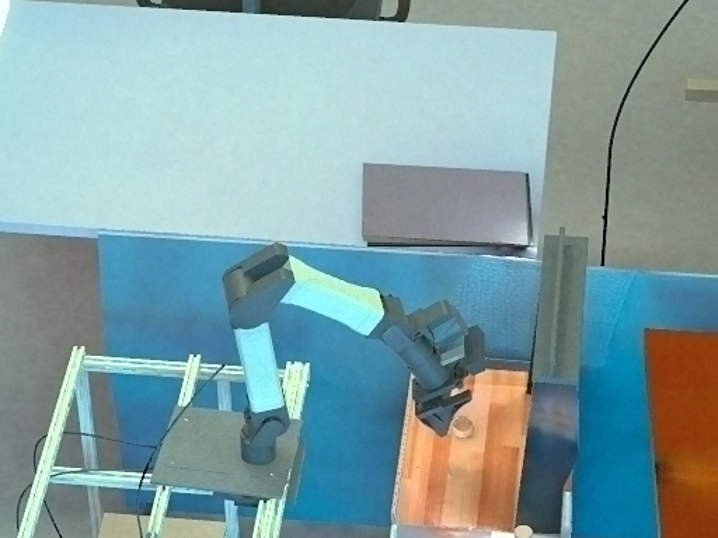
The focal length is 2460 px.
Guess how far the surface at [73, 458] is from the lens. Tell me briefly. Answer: The camera is separated from the surface at [73, 458] by 5.02 m.
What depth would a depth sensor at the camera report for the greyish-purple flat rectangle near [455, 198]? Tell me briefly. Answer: The z-distance from the camera to the greyish-purple flat rectangle near [455, 198] is 4.51 m.
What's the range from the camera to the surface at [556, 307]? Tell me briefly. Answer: In camera coordinates, the surface at [556, 307] has a depth of 3.95 m.
